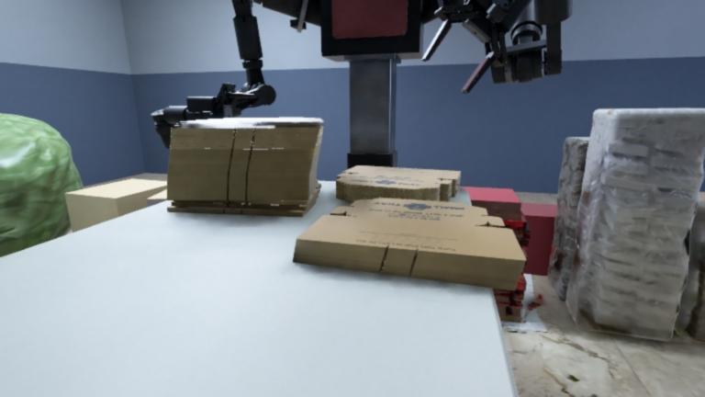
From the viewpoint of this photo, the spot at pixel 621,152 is 136 centimeters away.
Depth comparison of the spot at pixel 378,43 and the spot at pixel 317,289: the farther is the spot at pixel 378,43.
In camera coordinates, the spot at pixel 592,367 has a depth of 134 centimeters.
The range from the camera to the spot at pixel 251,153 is 64 centimeters.
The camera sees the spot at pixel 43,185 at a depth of 201 centimeters.
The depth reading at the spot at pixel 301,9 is 116 centimeters.
